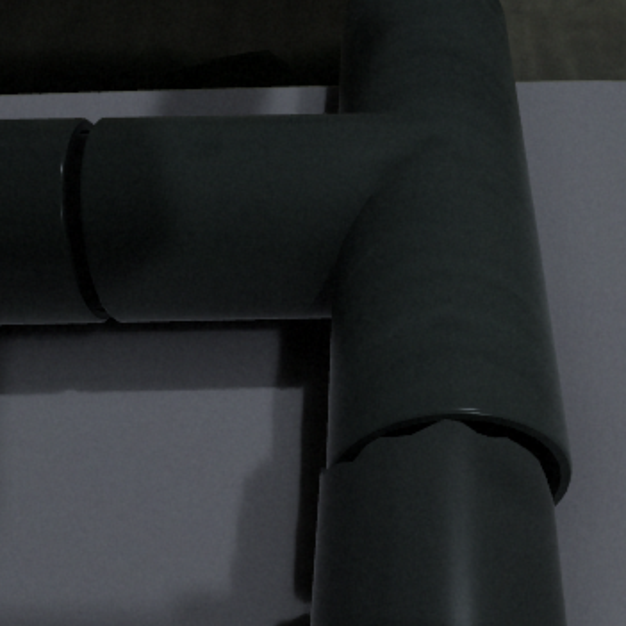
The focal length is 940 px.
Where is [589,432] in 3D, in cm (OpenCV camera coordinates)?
(4.3, 1.8, 14.1)

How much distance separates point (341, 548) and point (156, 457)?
2.27 inches

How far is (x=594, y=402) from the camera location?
14.5 cm

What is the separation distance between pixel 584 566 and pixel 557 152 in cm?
9.1

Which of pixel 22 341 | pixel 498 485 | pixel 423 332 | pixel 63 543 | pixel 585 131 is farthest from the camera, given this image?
pixel 585 131

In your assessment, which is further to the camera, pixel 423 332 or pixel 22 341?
pixel 22 341

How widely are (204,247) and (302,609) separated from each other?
5.3cm

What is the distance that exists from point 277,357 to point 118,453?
1.16 inches

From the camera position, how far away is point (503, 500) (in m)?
0.093

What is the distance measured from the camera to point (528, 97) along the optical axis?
0.200 meters

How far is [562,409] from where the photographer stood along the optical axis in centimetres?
11.6

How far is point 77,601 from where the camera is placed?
13.0 cm

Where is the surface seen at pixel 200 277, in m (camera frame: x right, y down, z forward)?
(-0.016, -0.005, 0.143)

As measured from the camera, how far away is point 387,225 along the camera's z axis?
0.131m

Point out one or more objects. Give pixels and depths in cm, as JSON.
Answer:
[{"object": "grey tee", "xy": [345, 236], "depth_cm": 13.8}]

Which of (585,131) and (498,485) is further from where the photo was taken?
(585,131)

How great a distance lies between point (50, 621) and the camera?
128 mm

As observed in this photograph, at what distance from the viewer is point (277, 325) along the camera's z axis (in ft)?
0.530
